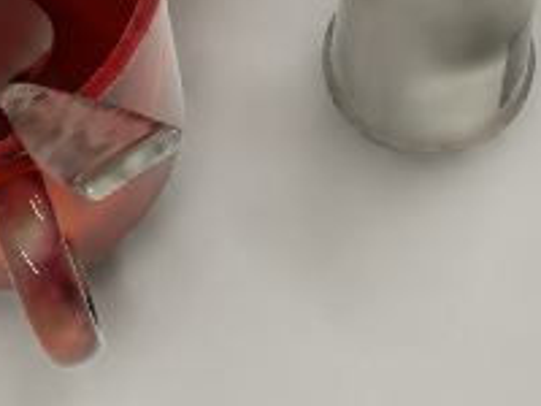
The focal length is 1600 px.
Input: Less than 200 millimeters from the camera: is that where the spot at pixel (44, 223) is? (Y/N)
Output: N
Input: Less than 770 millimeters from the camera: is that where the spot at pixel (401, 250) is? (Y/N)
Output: Y
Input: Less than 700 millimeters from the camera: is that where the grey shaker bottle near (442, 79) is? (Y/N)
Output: Y
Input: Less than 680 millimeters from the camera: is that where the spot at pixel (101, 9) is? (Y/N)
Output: Y
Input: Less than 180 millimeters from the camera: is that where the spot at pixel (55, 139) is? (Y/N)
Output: N
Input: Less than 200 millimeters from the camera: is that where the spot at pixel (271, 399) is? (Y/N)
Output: N
